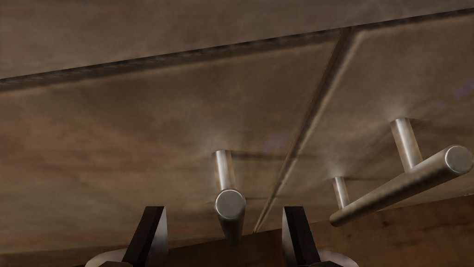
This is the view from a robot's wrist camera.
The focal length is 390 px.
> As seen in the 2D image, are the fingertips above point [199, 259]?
Yep.
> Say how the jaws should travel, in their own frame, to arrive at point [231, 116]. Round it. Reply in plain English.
To bring the fingertips to point [231, 116], the gripper must move 0 cm right, 4 cm up and 1 cm forward.
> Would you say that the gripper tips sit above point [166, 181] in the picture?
Nope.
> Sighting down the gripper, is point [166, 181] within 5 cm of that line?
Yep
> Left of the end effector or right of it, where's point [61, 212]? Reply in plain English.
To reach point [61, 212], the hand has to go left.
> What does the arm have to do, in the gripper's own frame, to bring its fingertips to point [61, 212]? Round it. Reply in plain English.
Using the gripper's own axes, the move from the fingertips to point [61, 212] is 11 cm left, 4 cm down and 9 cm forward.
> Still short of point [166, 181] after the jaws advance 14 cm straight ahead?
Nope
